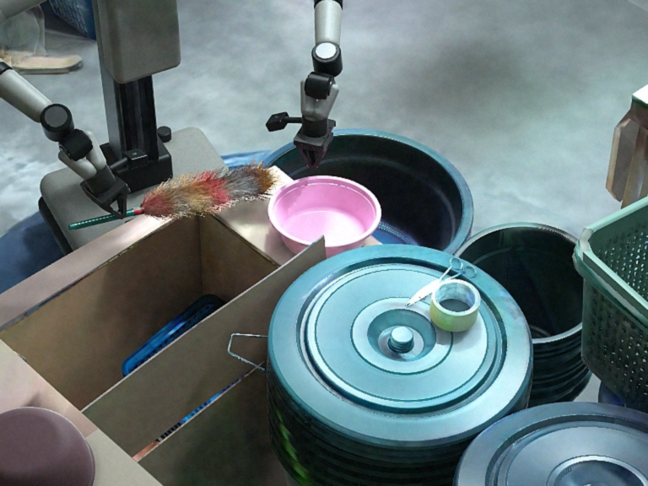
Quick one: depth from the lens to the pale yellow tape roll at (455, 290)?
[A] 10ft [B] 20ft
A

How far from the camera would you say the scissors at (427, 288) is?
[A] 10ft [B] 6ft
A

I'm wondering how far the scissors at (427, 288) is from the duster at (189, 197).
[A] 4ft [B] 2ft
B

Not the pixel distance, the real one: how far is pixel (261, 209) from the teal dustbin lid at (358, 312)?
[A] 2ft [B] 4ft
A

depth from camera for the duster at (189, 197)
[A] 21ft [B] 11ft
B

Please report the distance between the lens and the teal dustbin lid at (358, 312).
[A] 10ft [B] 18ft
A

